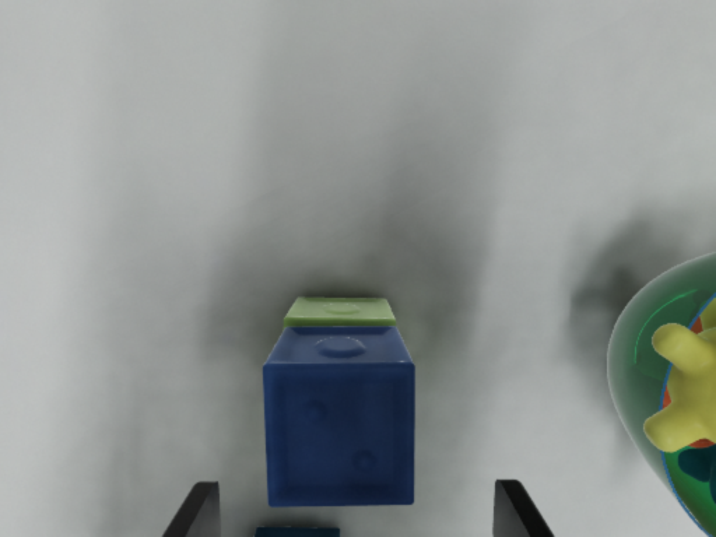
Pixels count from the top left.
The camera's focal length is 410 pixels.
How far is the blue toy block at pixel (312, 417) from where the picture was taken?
146 mm
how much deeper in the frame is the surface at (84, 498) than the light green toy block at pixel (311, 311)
45 mm
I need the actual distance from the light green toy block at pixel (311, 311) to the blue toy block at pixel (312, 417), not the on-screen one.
77 mm
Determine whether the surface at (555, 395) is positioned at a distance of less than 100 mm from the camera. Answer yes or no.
no
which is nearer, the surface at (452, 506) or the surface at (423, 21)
the surface at (423, 21)
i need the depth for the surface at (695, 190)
247 mm
